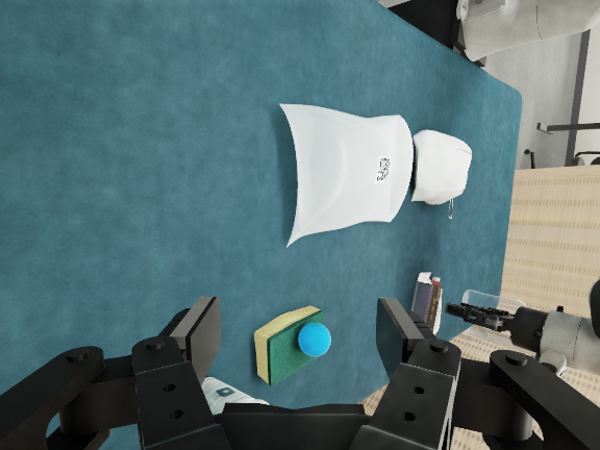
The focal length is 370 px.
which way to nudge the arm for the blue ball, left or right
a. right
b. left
a
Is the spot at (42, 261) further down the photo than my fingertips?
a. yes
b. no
b
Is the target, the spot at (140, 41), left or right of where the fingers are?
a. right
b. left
b
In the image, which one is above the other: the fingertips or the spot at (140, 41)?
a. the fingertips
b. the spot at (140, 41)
b
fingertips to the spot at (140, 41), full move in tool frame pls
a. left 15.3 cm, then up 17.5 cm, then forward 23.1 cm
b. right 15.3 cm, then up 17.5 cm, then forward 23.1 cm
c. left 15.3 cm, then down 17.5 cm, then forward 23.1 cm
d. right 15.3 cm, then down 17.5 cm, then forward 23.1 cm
a
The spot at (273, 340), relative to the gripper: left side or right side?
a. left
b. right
a
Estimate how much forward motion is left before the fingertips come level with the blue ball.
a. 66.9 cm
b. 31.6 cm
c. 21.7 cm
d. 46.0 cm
b
